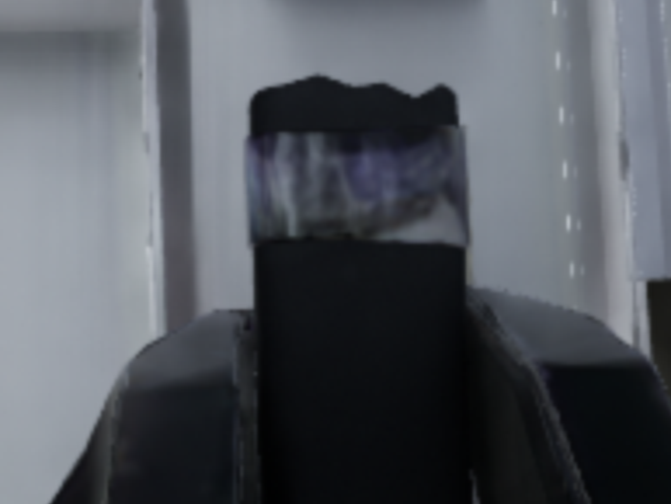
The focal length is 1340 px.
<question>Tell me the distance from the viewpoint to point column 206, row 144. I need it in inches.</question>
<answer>About 5.9 inches.</answer>
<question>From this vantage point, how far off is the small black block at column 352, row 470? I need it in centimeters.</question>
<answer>It's 9.4 centimeters away.</answer>
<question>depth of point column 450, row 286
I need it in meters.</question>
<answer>Maybe 0.096 meters.</answer>
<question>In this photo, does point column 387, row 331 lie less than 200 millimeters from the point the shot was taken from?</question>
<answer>Yes.</answer>
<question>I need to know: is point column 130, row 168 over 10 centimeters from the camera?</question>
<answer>Yes.</answer>
